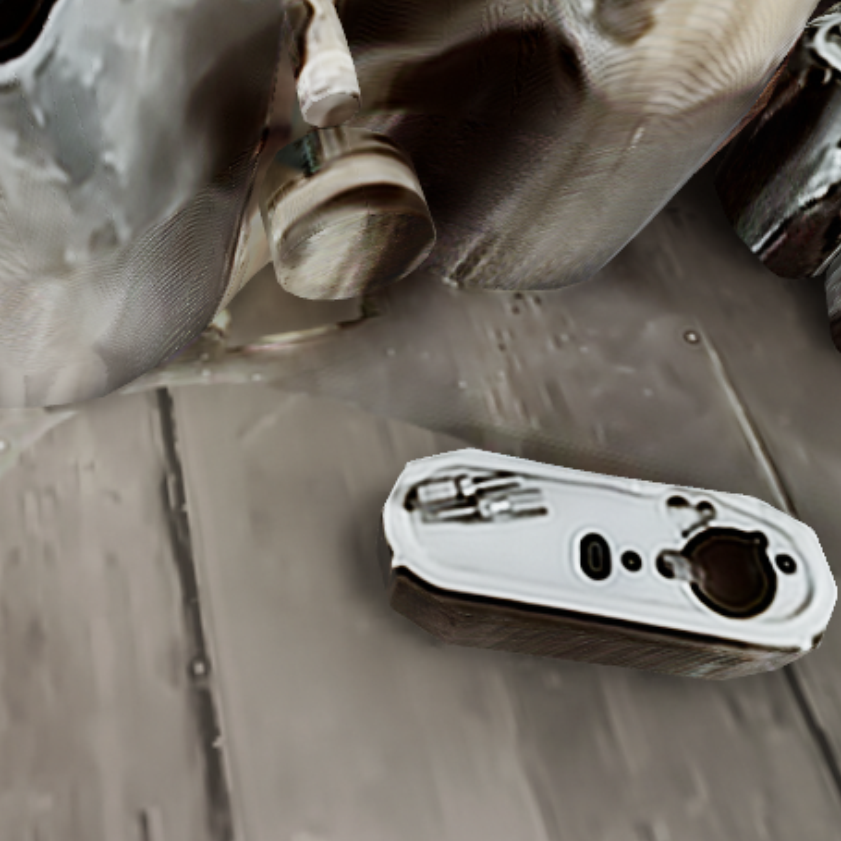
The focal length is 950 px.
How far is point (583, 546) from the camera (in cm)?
27.5
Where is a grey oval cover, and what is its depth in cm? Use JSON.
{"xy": [633, 540], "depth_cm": 27.7}
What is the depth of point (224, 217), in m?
0.29
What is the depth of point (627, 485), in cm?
28.6
